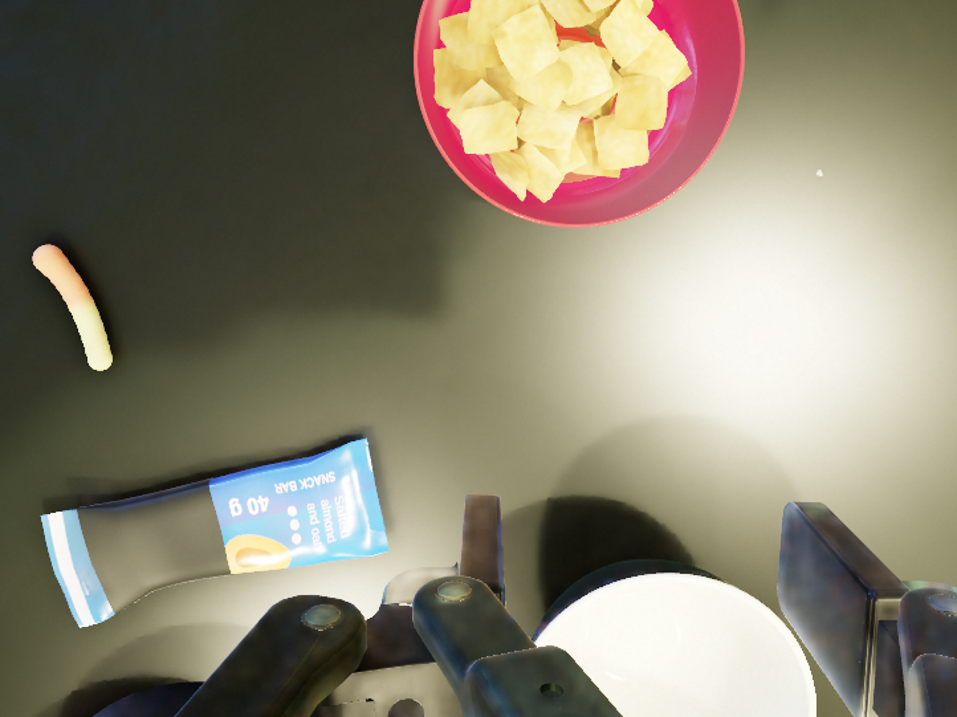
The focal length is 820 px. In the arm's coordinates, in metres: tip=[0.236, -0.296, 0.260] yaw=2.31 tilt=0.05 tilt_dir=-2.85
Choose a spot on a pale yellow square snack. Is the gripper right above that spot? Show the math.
Pale yellow square snack: at (546, 81)
Going straight down, the gripper lands at: (549, 360)
Offset right in the image ≈ -0.009 m
Offset up in the image ≈ 0.112 m
Image right, in the arm's axes = (cos(yaw), sin(yaw)) = (cos(2.31), sin(2.31)) = (-0.674, 0.739)
Image up, in the arm's axes = (-sin(yaw), cos(yaw)) = (-0.739, -0.674)
Move = offset right × image right + offset up × image up = -0.009 × (-0.674, 0.739) + 0.112 × (-0.739, -0.674) = (-0.077, -0.082) m
New position = tip + move = (0.236, -0.296) + (-0.077, -0.082) = (0.159, -0.378) m
Length of the move = √((-0.077)² + (-0.082)²) = 0.112 m
Lined up (within 0.02 m)? 0.112 ≥ 0.02, so no
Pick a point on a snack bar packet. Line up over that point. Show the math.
Snack bar packet: at (183, 545)
Going straight down, the gripper lands at: (549, 360)
Offset right in the image ≈ -0.156 m
Offset up in the image ≈ -0.082 m
Image right, in the arm's axes = (cos(yaw), sin(yaw)) = (cos(2.31), sin(2.31)) = (-0.674, 0.739)
Image up, in the arm's axes = (-sin(yaw), cos(yaw)) = (-0.739, -0.674)
Move = offset right × image right + offset up × image up = -0.156 × (-0.674, 0.739) + (-0.082) × (-0.739, -0.674) = (0.166, -0.060) m
New position = tip + move = (0.236, -0.296) + (0.166, -0.060) = (0.402, -0.356) m
Length of the move = √(0.166² + (-0.060)²) = 0.177 m
Lined up before moving (within 0.02 m)? 0.177 ≥ 0.02, so no
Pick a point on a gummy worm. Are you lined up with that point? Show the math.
Gummy worm: at (70, 294)
Going straight down, the gripper lands at: (549, 360)
Offset right in the image ≈ -0.201 m
Offset up in the image ≈ 0.025 m
Image right, in the arm's axes = (cos(yaw), sin(yaw)) = (cos(2.31), sin(2.31)) = (-0.674, 0.739)
Image up, in the arm's axes = (-sin(yaw), cos(yaw)) = (-0.739, -0.674)
Move = offset right × image right + offset up × image up = -0.201 × (-0.674, 0.739) + 0.025 × (-0.739, -0.674) = (0.117, -0.165) m
New position = tip + move = (0.236, -0.296) + (0.117, -0.165) = (0.353, -0.461) m
Length of the move = √(0.117² + (-0.165)²) = 0.202 m
Lined up (within 0.02 m)? 0.202 ≥ 0.02, so no
